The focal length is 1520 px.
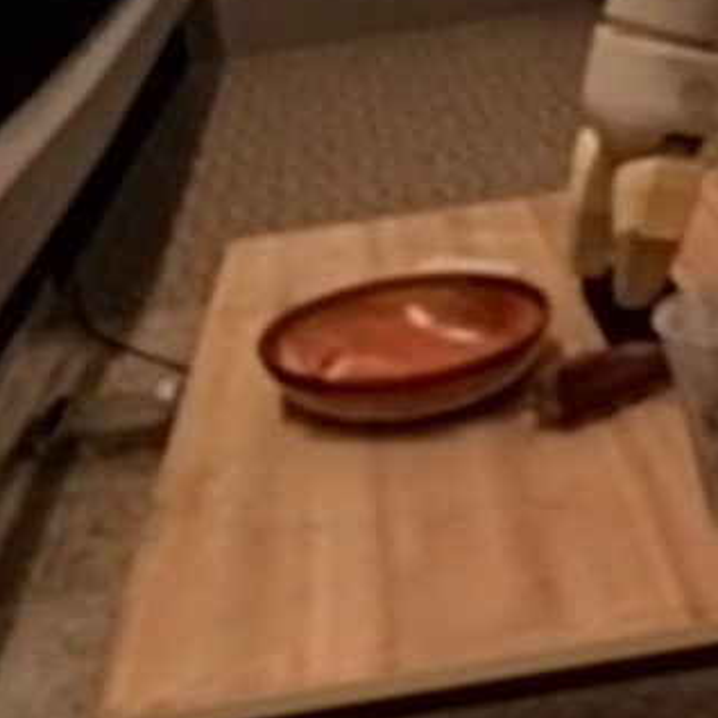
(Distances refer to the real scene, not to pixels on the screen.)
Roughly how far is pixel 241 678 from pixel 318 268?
65.7 centimetres

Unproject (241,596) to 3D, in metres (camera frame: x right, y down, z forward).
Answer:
(-0.064, 0.130, 0.845)

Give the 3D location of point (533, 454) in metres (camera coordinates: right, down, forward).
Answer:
(0.109, 0.060, 0.949)

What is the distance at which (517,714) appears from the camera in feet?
4.826

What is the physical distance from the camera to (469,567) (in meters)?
0.831

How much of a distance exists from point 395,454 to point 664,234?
0.223 metres

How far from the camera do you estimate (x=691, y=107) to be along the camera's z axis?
0.902m

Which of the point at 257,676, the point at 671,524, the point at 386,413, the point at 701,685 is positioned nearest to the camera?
the point at 257,676

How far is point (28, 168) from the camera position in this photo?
214.3 centimetres

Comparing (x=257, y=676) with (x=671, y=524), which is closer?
(x=257, y=676)

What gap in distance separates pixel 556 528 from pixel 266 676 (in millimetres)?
190

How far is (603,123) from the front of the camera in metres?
0.934

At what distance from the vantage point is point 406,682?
2.461 ft

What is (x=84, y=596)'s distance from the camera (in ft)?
6.054

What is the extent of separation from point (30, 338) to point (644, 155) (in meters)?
1.978

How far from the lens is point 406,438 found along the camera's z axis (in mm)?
1003

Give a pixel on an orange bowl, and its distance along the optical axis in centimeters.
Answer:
[411, 368], 109.1 centimeters

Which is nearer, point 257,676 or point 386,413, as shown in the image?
point 257,676
